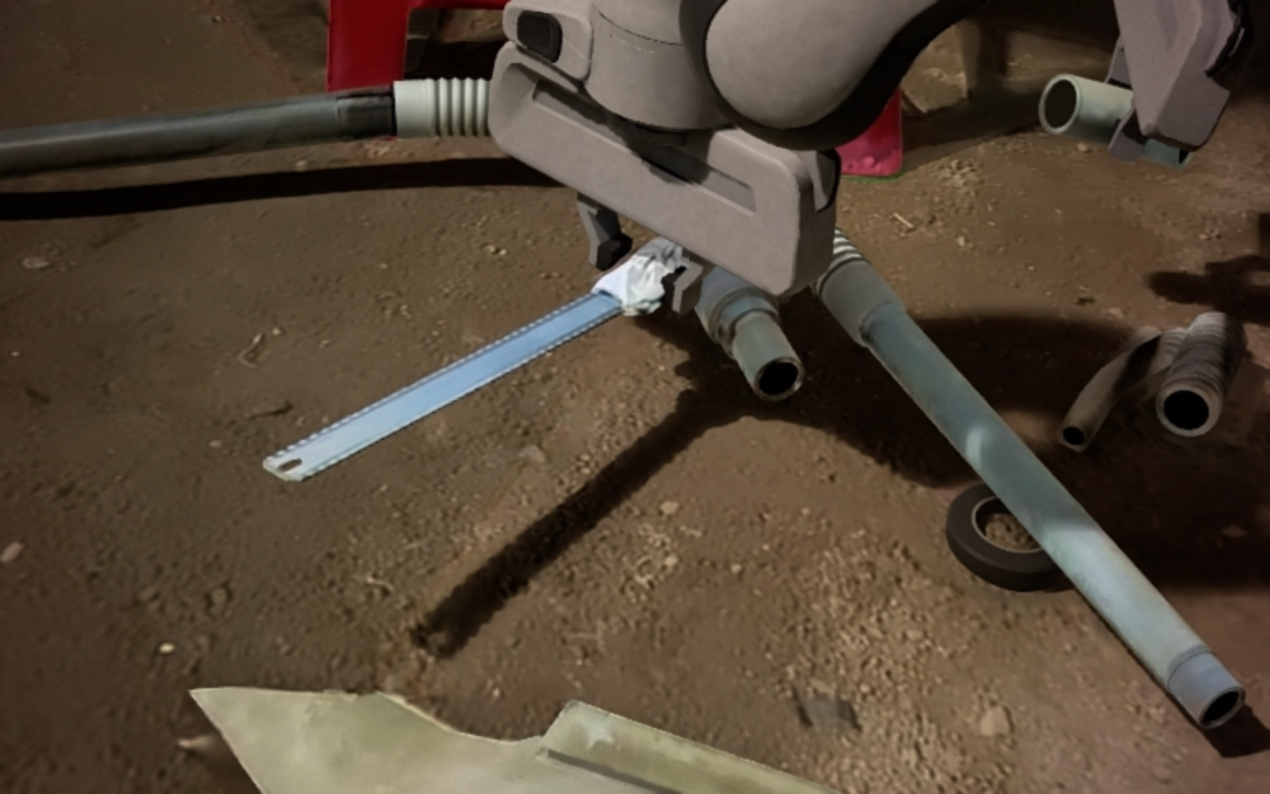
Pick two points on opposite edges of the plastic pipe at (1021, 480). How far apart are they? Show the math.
True size ≈ 2.9 cm
Edges: (1000, 500), (1042, 463)
Apparent size = √((1042 − 1000)² + (500 − 463)²) = 56 px
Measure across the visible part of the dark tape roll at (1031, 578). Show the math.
True size ≈ 6.6 cm
Edges: (953, 499), (1033, 591)
Apparent size = √((1033 − 953)² + (591 − 499)²) = 122 px
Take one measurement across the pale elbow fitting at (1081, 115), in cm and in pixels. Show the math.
True size ≈ 3.4 cm
Edges: (1076, 138), (1091, 80)
Apparent size = √((1091 − 1076)² + (138 − 80)²) = 60 px
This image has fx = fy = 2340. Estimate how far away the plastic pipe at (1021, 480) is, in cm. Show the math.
Depth = focal length × true size / apparent size = 2340 × 2.9 / 56 = 121.2 cm
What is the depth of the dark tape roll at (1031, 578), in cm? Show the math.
Depth = focal length × true size / apparent size = 2340 × 6.6 / 122 = 126.6 cm
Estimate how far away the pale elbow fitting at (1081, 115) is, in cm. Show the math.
Depth = focal length × true size / apparent size = 2340 × 3.4 / 60 = 132.6 cm
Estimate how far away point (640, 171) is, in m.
1.168
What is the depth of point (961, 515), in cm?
122.5
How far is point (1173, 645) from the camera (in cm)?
112.7
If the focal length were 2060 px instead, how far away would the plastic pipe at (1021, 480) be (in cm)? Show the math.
Depth = focal length × true size / apparent size = 2060 × 2.9 / 56 = 106.7 cm
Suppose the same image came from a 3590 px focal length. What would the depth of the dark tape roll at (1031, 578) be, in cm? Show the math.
Depth = focal length × true size / apparent size = 3590 × 6.6 / 122 = 194.2 cm
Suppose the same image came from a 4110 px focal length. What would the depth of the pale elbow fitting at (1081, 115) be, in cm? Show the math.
Depth = focal length × true size / apparent size = 4110 × 3.4 / 60 = 232.9 cm
